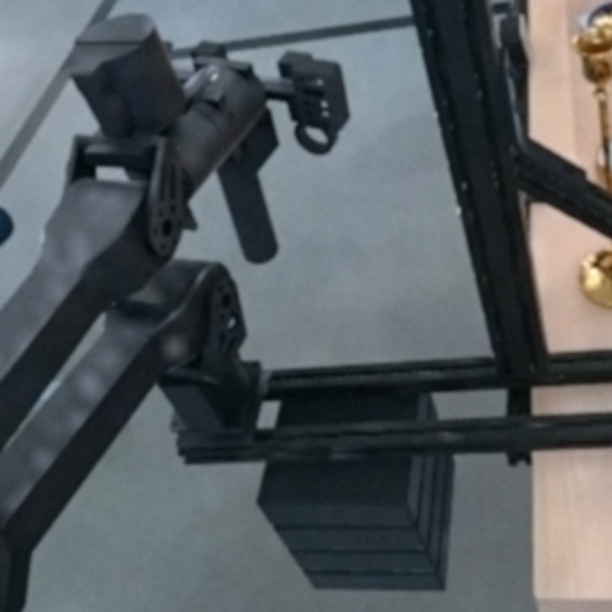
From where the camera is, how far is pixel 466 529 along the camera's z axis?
155.1cm

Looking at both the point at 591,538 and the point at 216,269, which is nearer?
the point at 591,538

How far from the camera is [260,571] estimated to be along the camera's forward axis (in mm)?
1625

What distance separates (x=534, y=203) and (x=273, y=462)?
0.334 meters

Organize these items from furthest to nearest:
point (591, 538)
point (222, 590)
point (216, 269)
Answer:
point (222, 590), point (216, 269), point (591, 538)

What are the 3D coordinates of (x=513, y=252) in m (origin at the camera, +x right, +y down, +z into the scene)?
(0.138, -0.035, 0.589)

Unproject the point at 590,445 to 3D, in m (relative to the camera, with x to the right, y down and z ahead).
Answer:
(0.205, 0.100, 0.643)

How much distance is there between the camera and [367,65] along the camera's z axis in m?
2.565

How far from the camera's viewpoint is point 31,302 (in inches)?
21.63

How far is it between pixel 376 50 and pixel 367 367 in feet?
6.697

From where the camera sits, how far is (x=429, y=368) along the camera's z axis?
720 mm

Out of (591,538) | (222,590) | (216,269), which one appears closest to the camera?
(591,538)

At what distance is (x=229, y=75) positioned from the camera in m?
0.664

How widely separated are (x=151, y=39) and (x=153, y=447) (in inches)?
55.13

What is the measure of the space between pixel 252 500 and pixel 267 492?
1034 mm

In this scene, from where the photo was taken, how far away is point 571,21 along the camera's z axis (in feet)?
3.265

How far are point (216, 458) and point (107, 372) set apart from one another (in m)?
0.167

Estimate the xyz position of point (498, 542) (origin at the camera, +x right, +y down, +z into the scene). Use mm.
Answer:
(323, 393, 1518)

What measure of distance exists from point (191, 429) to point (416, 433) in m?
0.175

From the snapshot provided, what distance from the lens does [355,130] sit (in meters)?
2.376

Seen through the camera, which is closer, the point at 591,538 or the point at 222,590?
the point at 591,538

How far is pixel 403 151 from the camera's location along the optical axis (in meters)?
2.260
